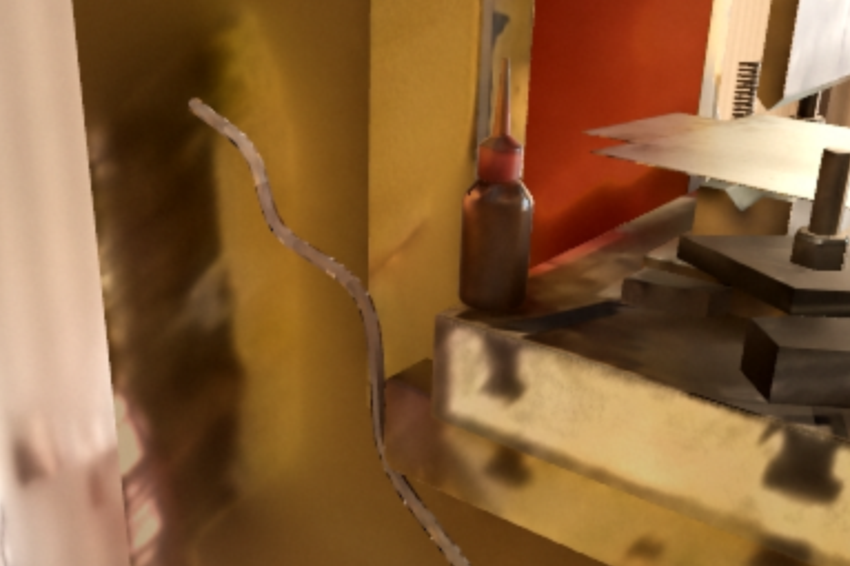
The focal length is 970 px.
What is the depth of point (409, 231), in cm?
61.0
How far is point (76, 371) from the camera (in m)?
1.447
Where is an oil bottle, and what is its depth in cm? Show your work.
Location: (484, 220)
Opposite edges: (491, 310), (498, 182)
Size in pixels = √((498 - 491)² + (310 - 182)²) = 128 px
Actual size ≈ 7.3 cm
Depth = focal length · actual size / size in pixels = 970 · 7.3 / 128 = 55.3 cm
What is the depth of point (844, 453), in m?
0.429
